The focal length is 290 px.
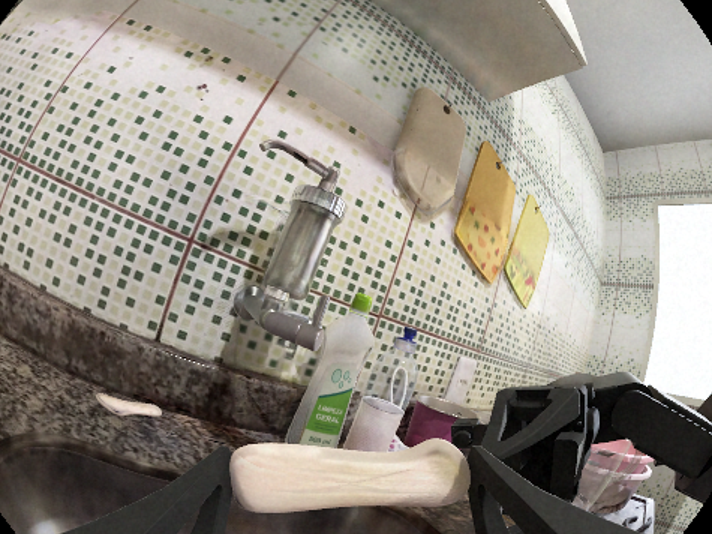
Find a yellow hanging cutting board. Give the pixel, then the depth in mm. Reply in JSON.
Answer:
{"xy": [516, 272], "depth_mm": 687}

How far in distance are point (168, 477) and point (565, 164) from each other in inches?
56.36

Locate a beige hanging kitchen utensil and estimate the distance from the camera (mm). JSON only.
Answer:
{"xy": [436, 138], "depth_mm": 518}

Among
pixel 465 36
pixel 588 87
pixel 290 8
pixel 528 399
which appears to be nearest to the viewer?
pixel 528 399

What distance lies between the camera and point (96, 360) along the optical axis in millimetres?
251

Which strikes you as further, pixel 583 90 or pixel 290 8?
pixel 583 90

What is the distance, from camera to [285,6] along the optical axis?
371mm

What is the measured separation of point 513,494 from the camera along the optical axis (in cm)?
5.6

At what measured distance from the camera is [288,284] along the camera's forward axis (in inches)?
12.29

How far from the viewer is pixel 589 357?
119.2 cm

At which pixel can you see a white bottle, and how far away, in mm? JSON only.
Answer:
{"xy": [345, 345], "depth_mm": 360}

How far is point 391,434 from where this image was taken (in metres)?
0.317

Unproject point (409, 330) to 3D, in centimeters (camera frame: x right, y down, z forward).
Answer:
(6.6, 7.7, 34.8)

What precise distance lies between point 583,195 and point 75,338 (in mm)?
1698

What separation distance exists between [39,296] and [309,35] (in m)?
0.574

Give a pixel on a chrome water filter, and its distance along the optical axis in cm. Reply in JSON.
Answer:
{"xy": [299, 248], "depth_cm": 31.7}

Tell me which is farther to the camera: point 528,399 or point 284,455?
point 528,399

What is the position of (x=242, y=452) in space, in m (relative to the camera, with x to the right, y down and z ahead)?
(-0.041, 0.067, 0.086)

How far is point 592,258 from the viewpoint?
1140 millimetres

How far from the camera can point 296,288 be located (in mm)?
316

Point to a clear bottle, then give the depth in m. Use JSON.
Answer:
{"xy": [373, 411], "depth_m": 0.317}

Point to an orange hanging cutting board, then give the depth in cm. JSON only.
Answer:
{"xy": [478, 228], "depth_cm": 59.8}

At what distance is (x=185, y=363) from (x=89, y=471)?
188 mm
